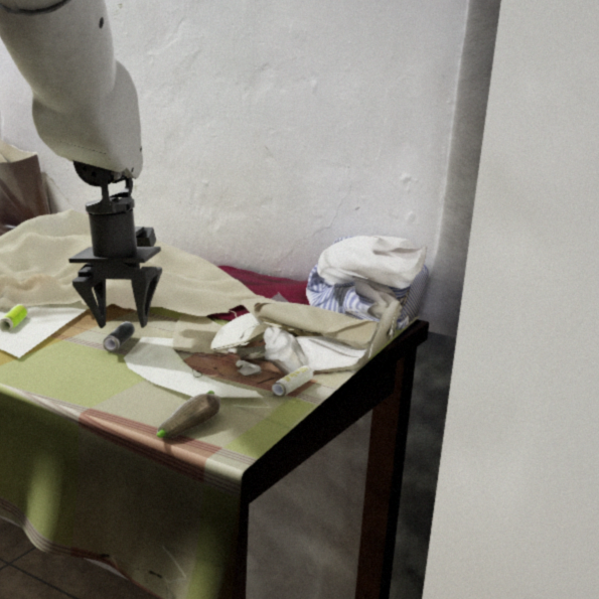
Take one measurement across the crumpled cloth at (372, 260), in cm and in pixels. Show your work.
True size ≈ 10.9 cm
Edge pixels: (345, 239), (406, 286)
Apparent size = √((406 − 345)² + (286 − 239)²) = 77 px
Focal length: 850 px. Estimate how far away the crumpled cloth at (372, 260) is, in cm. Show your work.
Depth = focal length × true size / apparent size = 850 × 10.9 / 77 = 120.3 cm
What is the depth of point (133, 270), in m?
1.07
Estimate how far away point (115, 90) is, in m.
0.90
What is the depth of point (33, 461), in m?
1.00
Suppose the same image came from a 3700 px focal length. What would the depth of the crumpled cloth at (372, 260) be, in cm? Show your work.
Depth = focal length × true size / apparent size = 3700 × 10.9 / 77 = 523.8 cm
